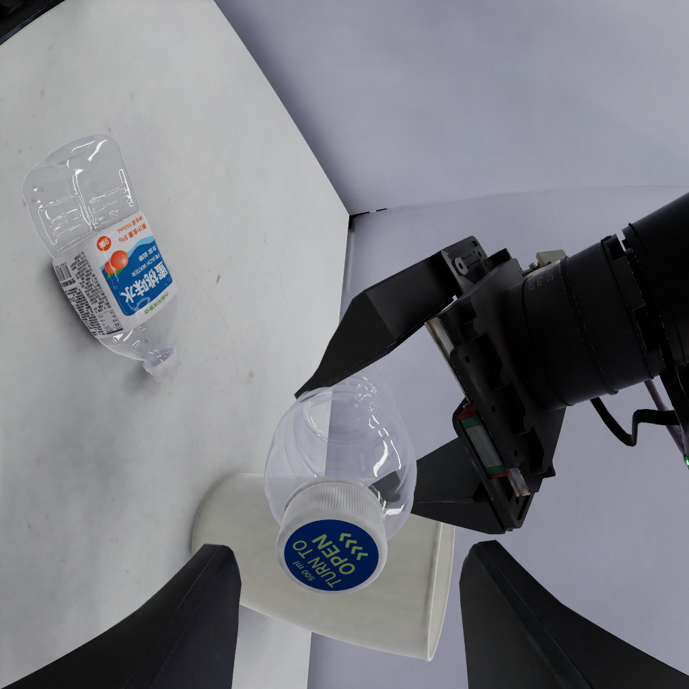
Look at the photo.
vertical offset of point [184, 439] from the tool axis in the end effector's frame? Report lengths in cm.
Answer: 5.3 cm down.
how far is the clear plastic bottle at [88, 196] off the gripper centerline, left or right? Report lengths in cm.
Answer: 16.6 cm left.
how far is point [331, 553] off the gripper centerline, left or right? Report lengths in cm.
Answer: 0.5 cm left.
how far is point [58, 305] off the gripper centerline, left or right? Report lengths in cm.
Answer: 21.7 cm left.
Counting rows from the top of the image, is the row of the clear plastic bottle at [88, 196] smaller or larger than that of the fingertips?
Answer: Smaller.
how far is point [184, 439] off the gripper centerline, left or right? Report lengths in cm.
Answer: 16.3 cm left.
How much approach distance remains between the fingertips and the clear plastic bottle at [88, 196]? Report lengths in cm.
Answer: Approx. 11.6 cm.
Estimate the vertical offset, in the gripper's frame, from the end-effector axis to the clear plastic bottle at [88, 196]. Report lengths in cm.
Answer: 14.5 cm up.
